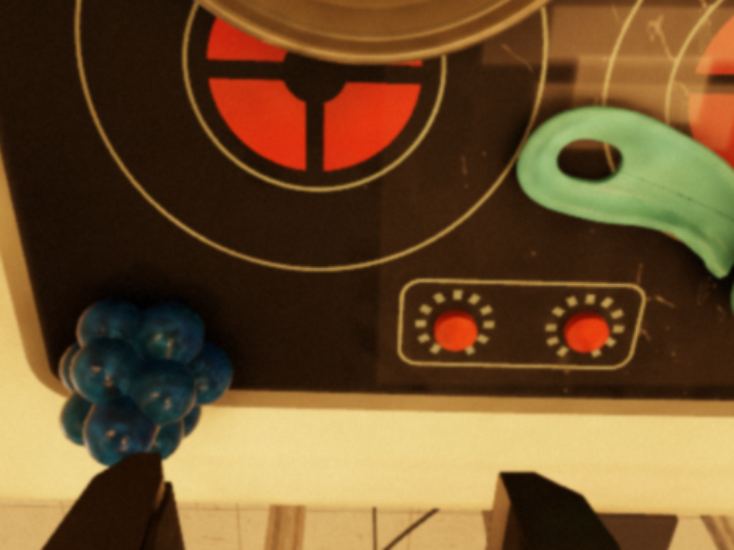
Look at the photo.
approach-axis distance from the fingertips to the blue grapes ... 48 mm
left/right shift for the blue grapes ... 56 mm to the left
